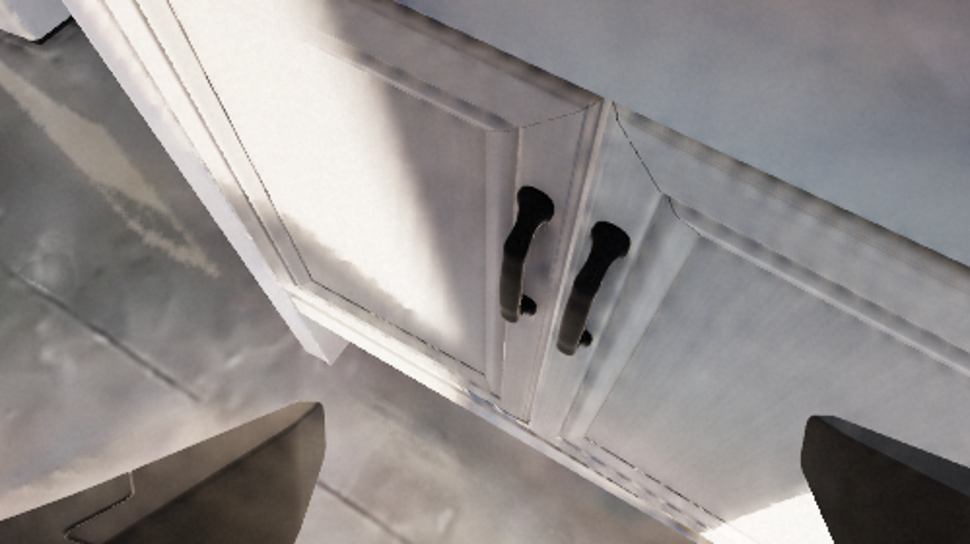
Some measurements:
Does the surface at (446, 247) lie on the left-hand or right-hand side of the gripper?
Left

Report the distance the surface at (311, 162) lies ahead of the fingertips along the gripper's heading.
30.5 centimetres

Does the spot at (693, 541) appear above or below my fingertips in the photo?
Below

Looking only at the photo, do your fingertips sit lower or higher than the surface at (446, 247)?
Lower

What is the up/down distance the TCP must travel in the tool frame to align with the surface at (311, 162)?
Up: 2.4 centimetres

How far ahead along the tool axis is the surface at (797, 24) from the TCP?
7.2 centimetres

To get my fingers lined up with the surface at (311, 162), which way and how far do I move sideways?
Left: 13.8 centimetres

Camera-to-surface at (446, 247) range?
39.7 centimetres

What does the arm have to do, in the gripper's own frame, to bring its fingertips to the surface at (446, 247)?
Left: 5.5 centimetres; down: 2.8 centimetres; forward: 29.0 centimetres

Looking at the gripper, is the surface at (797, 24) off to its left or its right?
Right

